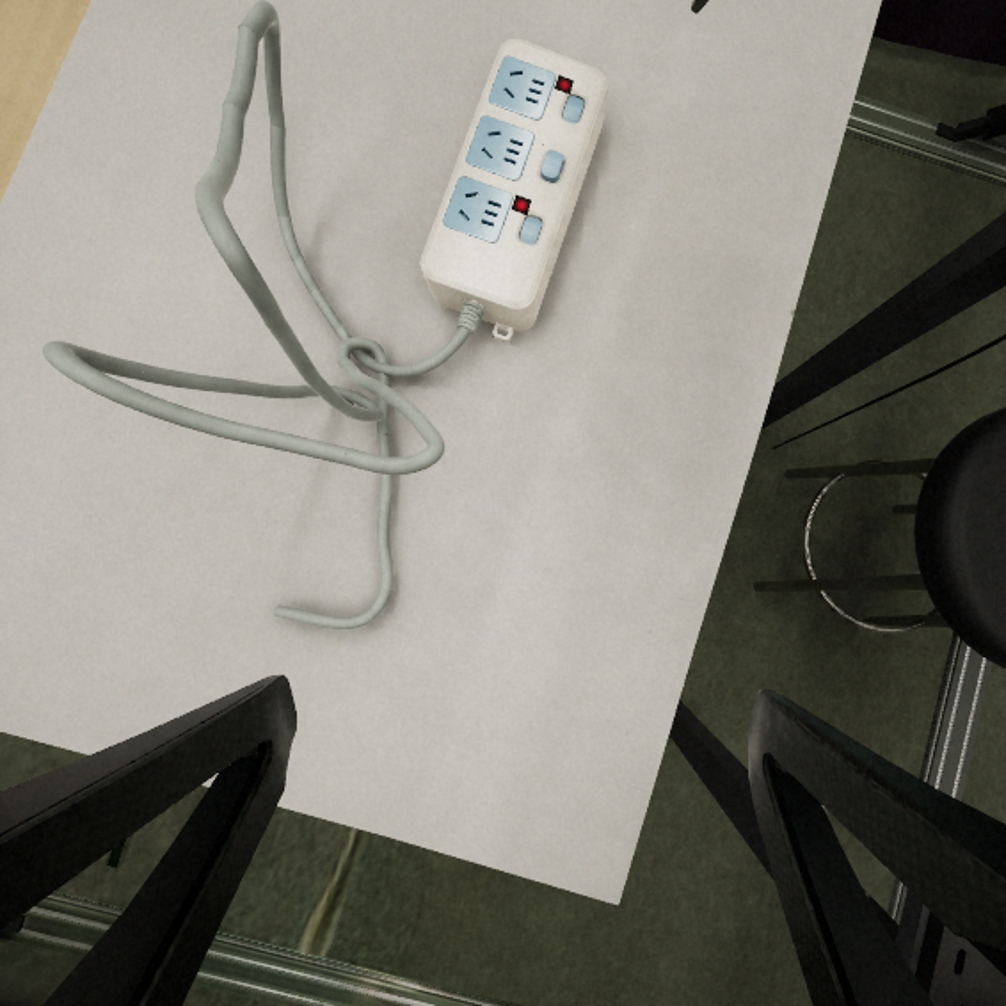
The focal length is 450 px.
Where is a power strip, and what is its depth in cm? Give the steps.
Position in the image: (487, 205)
Edge pixels: (464, 328), (559, 53)
Size in pixels = √((559 − 464)² + (328 − 53)²) = 291 px
Real size ≈ 18.1 cm
Depth = focal length × real size / size in pixels = 450 × 18.1 / 291 = 28.0 cm
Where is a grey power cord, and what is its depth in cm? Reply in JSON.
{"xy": [208, 185], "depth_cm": 13.8}
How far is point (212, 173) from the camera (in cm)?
14.7
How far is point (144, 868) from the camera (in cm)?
83.5
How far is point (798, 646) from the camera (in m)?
0.943
